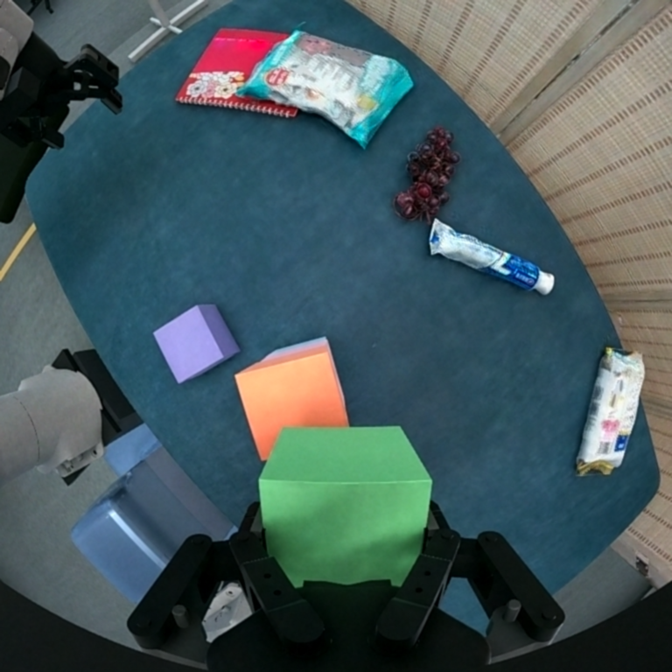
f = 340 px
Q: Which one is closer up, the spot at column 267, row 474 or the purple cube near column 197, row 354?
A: the spot at column 267, row 474
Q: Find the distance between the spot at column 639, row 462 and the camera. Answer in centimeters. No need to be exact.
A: 47 centimeters
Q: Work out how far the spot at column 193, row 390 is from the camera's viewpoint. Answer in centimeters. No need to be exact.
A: 45 centimeters
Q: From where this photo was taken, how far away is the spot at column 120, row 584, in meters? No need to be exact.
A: 0.44 meters
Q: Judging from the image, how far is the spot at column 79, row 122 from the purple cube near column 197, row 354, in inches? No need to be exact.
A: 21 inches
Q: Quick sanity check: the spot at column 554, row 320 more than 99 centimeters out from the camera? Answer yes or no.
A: no
